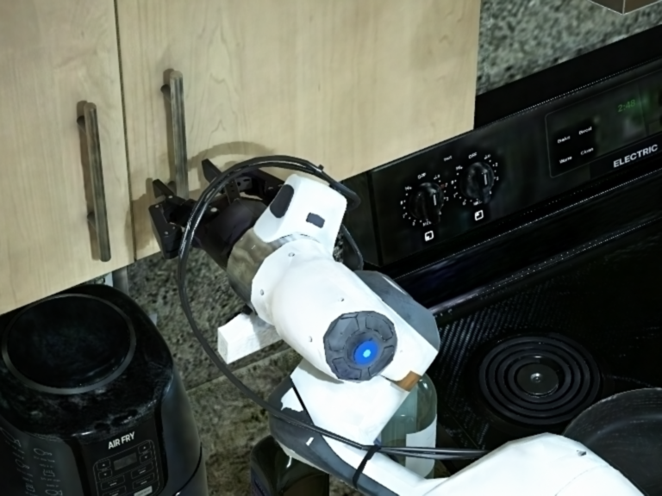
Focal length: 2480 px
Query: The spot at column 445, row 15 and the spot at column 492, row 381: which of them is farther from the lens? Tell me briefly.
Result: Looks like the spot at column 492, row 381.
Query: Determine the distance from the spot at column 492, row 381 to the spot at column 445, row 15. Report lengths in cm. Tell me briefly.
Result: Around 72 cm, point to point.
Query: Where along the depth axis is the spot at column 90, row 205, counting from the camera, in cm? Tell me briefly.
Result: 244 cm.
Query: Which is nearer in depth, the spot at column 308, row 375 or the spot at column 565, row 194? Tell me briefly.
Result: I'd say the spot at column 308, row 375.
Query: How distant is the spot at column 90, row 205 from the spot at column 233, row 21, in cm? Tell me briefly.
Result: That's roughly 23 cm.
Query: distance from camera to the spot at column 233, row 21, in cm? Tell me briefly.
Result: The spot at column 233, row 21 sits about 238 cm away.
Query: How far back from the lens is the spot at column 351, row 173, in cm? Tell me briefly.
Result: Around 261 cm.
